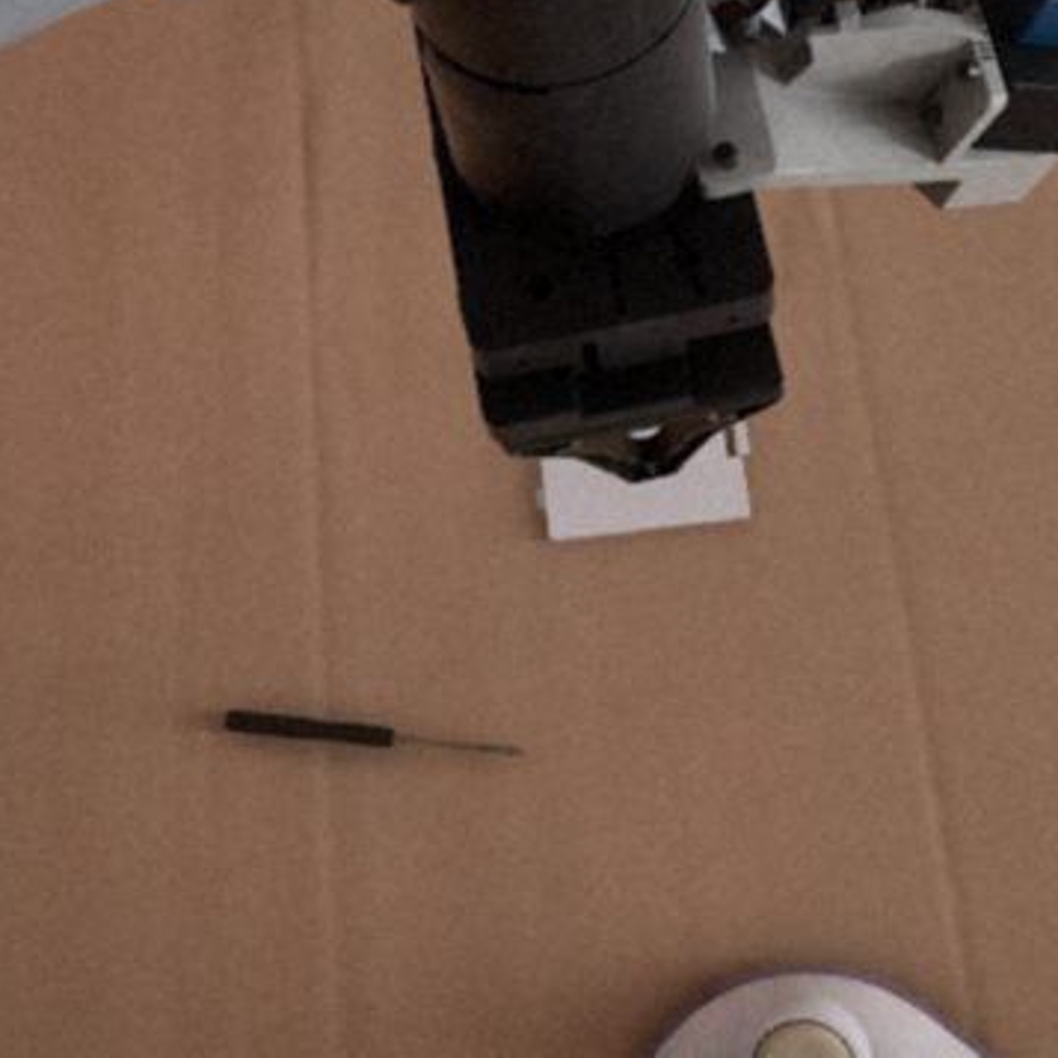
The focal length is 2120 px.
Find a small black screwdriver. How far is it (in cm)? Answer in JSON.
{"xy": [374, 733], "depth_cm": 60.4}
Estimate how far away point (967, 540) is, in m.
0.627
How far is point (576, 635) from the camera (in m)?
0.621
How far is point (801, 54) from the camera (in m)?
0.447
